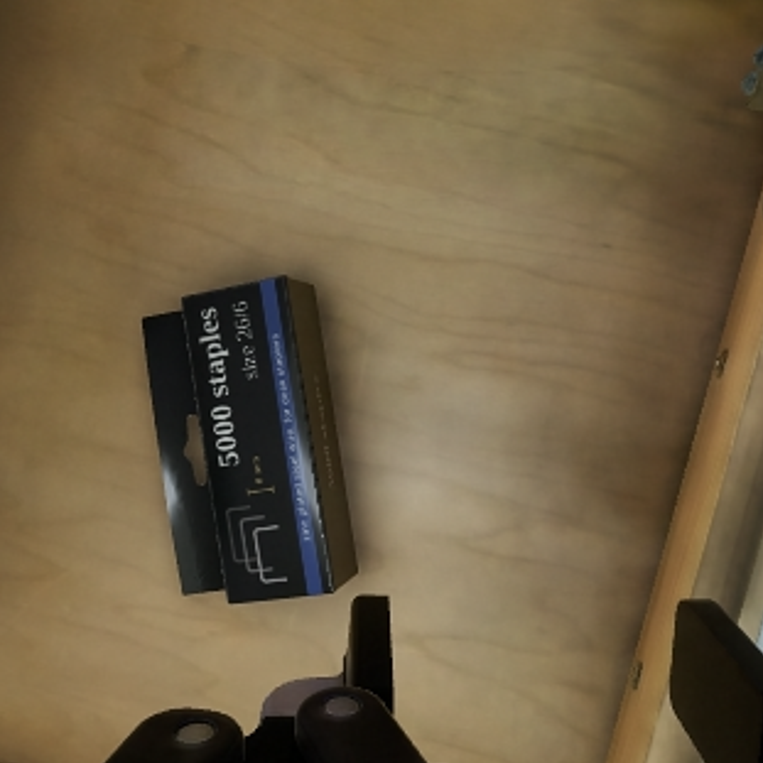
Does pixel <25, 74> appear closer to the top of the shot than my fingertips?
Yep
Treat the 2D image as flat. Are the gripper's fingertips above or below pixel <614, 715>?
Above
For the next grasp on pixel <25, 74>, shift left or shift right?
Left
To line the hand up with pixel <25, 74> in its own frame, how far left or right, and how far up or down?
Left by 6.7 inches, up by 5.4 inches
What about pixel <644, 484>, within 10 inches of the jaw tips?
Yep
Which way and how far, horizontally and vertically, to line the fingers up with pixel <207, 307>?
Left by 3.4 inches, up by 2.0 inches
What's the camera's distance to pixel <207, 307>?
11.8 inches
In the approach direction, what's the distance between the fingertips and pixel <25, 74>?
8.6 inches
